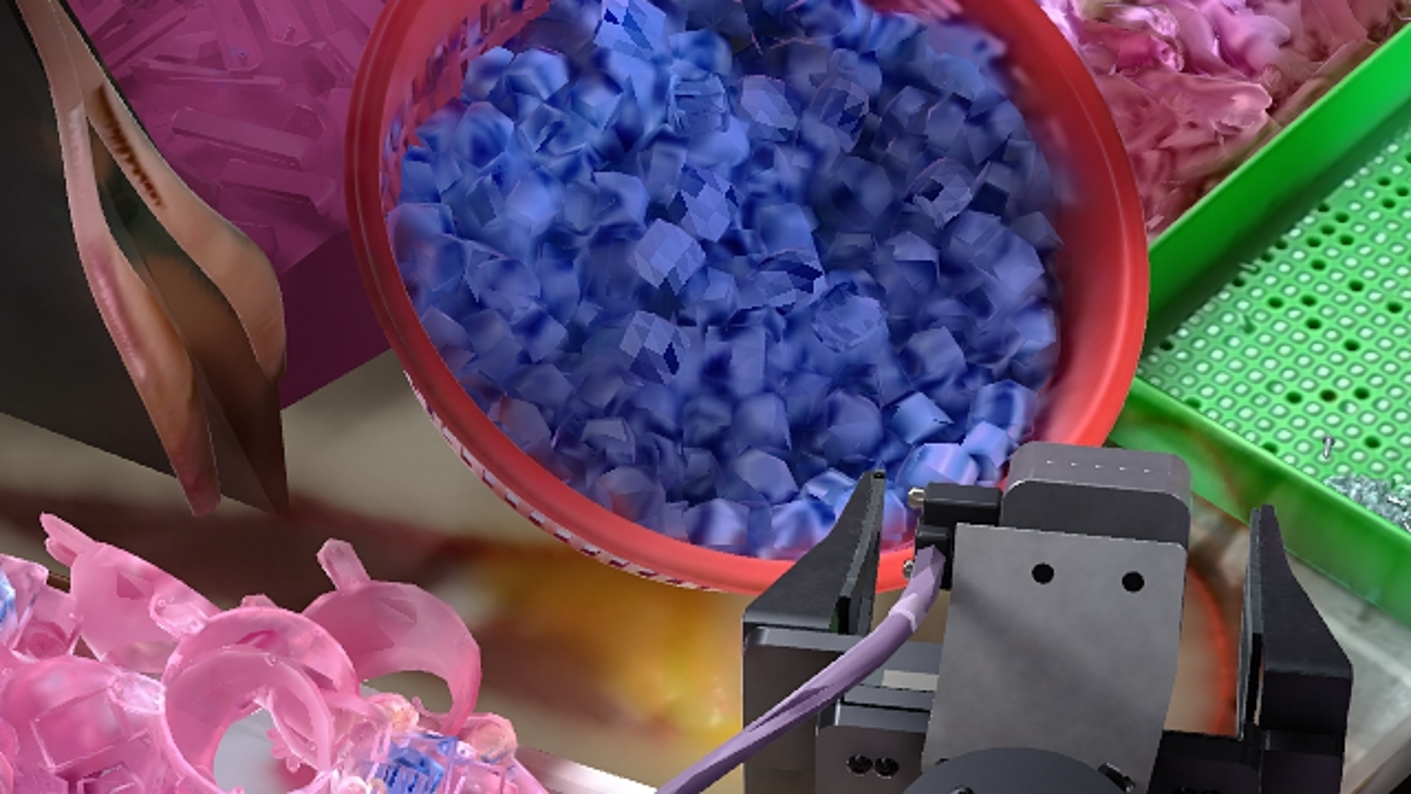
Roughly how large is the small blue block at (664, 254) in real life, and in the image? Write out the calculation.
True size ≈ 1.8 cm
Edges: (642, 238), (694, 277)
Apparent size = √((694 − 642)² + (277 − 238)²) = 65 px
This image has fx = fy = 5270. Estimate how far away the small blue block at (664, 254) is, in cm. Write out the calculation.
Depth = focal length × true size ÷ apparent size = 5270 × 1.8 ÷ 65 = 145.9 cm
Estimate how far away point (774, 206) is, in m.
1.483
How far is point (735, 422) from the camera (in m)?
1.453
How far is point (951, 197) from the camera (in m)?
1.490
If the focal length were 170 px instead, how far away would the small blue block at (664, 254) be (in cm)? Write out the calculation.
Depth = focal length × true size ÷ apparent size = 170 × 1.8 ÷ 65 = 4.7 cm
